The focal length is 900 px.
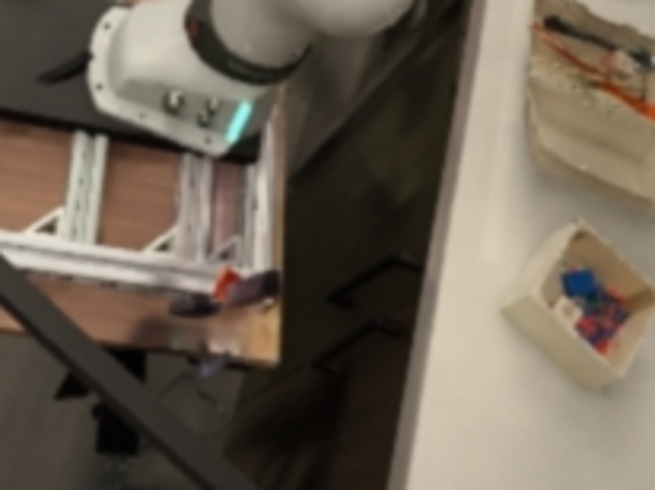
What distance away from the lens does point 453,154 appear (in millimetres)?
1123

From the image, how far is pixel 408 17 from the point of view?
5.068ft

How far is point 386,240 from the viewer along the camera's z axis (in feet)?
4.209

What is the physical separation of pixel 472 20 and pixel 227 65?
1.539 ft

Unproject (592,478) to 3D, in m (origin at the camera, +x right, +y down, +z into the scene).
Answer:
(0.282, 0.248, 1.011)

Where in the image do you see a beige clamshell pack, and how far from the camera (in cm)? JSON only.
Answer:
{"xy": [612, 160], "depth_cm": 118.9}

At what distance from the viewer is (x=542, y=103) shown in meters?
1.164

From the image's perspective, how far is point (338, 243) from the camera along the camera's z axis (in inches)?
58.36

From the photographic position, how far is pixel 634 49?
1.271 m

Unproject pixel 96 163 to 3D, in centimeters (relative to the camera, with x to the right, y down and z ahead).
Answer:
(-25.1, -8.9, 95.7)

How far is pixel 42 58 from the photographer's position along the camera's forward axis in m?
0.950

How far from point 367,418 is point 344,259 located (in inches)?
14.24

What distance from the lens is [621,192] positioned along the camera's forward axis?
1.099m
